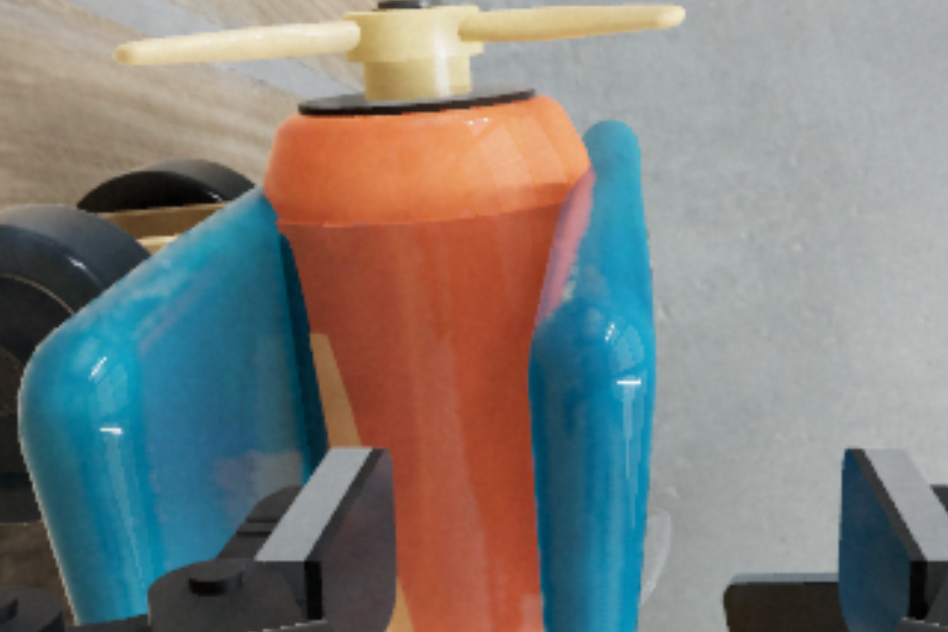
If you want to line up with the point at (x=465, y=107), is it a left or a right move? Going by the photo, left.
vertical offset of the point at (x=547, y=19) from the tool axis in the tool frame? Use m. You'd move 0.06 m up.
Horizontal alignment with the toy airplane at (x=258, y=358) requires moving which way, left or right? It's left for the toy airplane at (x=258, y=358).
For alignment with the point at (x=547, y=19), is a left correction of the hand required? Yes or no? yes
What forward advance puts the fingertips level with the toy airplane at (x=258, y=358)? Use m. Still 0.09 m.
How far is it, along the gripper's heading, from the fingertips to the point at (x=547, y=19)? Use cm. Close to 13 cm.
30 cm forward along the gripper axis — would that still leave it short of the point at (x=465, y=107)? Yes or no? no
